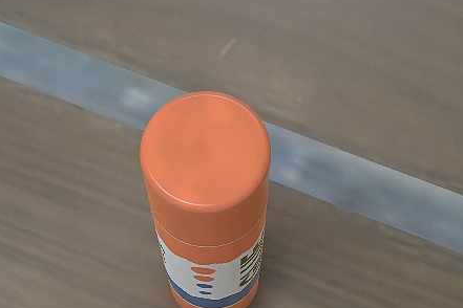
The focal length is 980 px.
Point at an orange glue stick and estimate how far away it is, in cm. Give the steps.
Position in the image: (192, 281)
Edges: (164, 267), (261, 257)
Apparent span = sqrt((261 - 164)^2 + (267 - 257)^2) = 98 px
Actual span ≈ 2.6 cm
Depth = focal length * actual span / apparent span = 980 * 2.6 / 98 = 26.0 cm
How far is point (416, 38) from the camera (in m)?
0.323
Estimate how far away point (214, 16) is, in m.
0.329
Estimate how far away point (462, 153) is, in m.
0.309
